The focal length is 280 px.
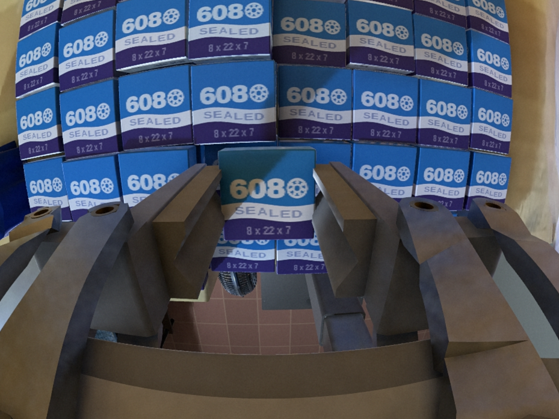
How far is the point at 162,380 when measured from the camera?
0.021 m

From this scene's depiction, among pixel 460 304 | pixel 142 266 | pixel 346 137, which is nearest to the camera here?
pixel 460 304

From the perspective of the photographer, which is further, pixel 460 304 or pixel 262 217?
pixel 262 217

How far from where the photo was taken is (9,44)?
112 mm

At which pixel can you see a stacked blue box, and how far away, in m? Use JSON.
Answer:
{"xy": [164, 122], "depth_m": 0.113}

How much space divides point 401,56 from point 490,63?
0.064 m

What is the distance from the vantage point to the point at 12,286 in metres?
0.782

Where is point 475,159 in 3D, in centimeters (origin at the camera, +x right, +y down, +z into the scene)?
(11.4, -3.0, 13.5)

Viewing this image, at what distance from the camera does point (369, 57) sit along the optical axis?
0.119 m

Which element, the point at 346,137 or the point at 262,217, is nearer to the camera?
the point at 262,217

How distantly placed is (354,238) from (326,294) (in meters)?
0.900

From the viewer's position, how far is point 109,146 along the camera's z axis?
4.49 inches

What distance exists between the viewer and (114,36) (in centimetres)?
9.8

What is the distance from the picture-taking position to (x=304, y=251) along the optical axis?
0.486 feet

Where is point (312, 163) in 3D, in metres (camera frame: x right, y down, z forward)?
(0.012, -0.017, 0.102)

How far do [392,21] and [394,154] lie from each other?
0.070 meters

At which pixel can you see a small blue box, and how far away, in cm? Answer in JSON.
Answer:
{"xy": [147, 35], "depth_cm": 9.9}

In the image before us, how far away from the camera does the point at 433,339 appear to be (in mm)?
23
